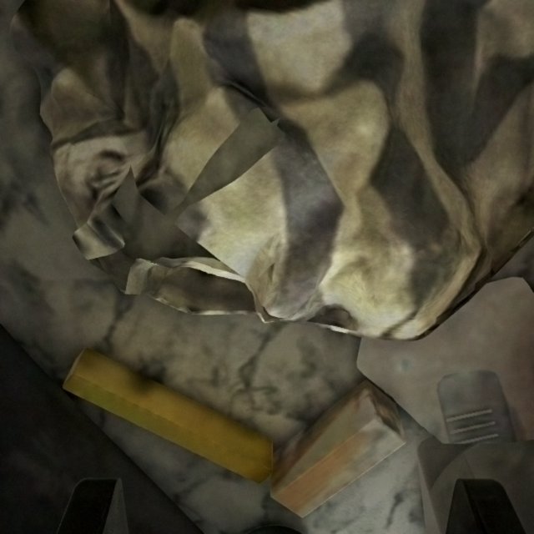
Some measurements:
(1) In the wrist view, how should the gripper be shifted to sit in line with the spot at pixel (31, 31) (centimetres)?
Solution: 8.6 cm left; 6.6 cm up.
(2) what's the forward distance to the wooden block @ (370, 423) from the fingertips along the gripper's axis
Give it in centimetres.
Solution: Roughly 15.4 cm.
(3) If the gripper were to line up with the wooden block @ (370, 423), would it shift left or right?
Solution: Right.
(4) Identify whether the spot at pixel (334, 481) is left or right of the gripper in the image.
Solution: Right.
(5) Determine the axial distance between the fingertips and the spot at pixel (334, 481). Give it in centimetres.
Solution: Roughly 15.5 cm.
(6) How much lateral travel brings the tool tip in line with the spot at pixel (99, 464) (centimetres)?
Solution: 9.3 cm left.
